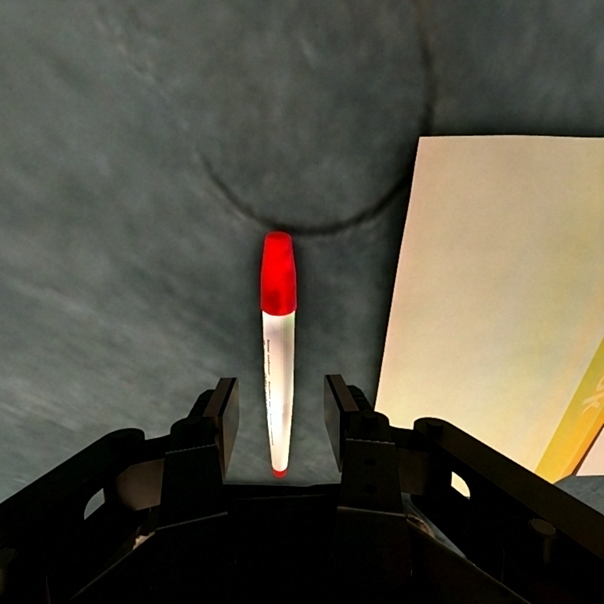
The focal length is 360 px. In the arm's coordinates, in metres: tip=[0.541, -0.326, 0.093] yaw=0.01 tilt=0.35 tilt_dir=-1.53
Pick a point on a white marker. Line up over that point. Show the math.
White marker: at (274, 345)
Going straight down, the gripper lands at: (280, 372)
Gap right in the image ≈ -0.002 m
Gap up in the image ≈ 0.016 m
Image right, in the arm's axes = (cos(yaw), sin(yaw)) = (cos(0.01), sin(0.01)) = (1.000, 0.010)
Image up, in the arm's axes = (-sin(yaw), cos(yaw)) = (-0.010, 1.000)
Move = gap right × image right + gap up × image up = -0.002 × (1.000, 0.010) + 0.016 × (-0.010, 1.000) = (-0.002, 0.016) m
Goal = tip + move = (0.541, -0.326) + (-0.002, 0.016) = (0.539, -0.310) m
Length of the move = √((-0.002)² + 0.016²) = 0.016 m
Already lined up (within 0.02 m)? 0.016 < 0.02, so yes
